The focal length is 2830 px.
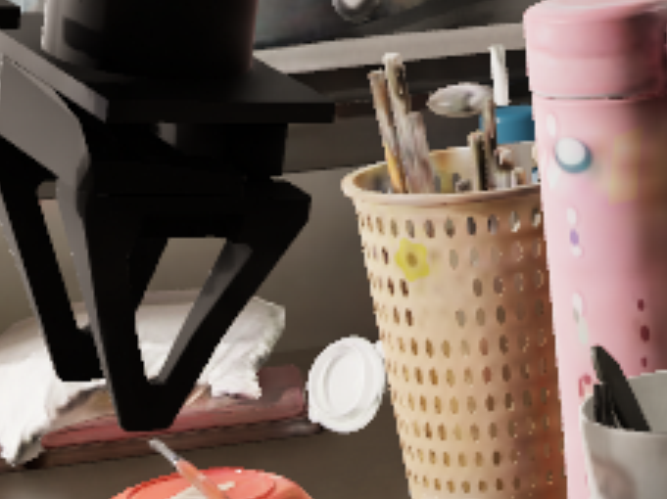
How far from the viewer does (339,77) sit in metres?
1.224

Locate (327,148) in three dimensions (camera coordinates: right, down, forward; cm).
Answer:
(-0.2, -4.4, 123.9)

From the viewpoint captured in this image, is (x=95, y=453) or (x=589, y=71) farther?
(x=95, y=453)

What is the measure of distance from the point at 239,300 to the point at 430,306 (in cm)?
29.3

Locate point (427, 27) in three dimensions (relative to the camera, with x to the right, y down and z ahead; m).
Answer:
(0.041, -0.097, 1.241)

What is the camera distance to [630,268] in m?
0.950

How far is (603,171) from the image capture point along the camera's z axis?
0.944 meters

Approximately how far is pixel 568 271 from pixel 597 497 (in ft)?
0.527

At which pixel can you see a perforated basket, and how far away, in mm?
(486,485), 1086 mm

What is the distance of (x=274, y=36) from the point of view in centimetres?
122.1

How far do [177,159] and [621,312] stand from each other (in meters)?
0.237

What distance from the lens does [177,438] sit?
1.289 metres

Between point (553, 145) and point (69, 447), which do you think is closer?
point (553, 145)

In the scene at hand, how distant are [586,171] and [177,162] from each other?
22.3cm

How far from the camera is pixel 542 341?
42.26 inches

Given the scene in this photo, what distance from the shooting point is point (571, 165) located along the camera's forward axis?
0.951 meters

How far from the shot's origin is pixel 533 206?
105.4 centimetres
